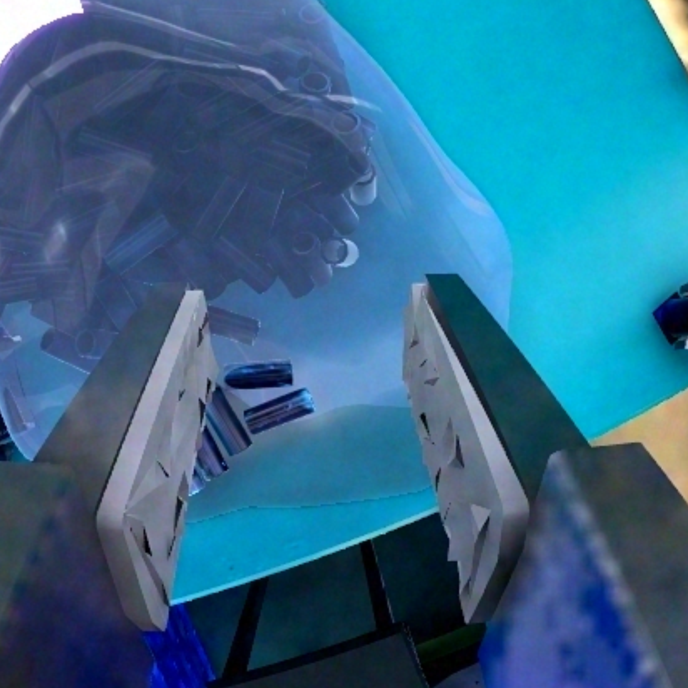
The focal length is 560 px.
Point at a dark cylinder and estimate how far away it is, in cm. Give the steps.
Position in the image: (301, 408)
Edge pixels: (246, 424), (310, 399)
Apparent size = √((310 − 246)² + (424 − 399)²) = 69 px
True size ≈ 3.1 cm
Distance = focal length × true size / apparent size = 560 × 3.1 / 69 = 25.2 cm
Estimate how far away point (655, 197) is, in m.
0.252
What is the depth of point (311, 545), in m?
0.257
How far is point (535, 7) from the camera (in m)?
0.256
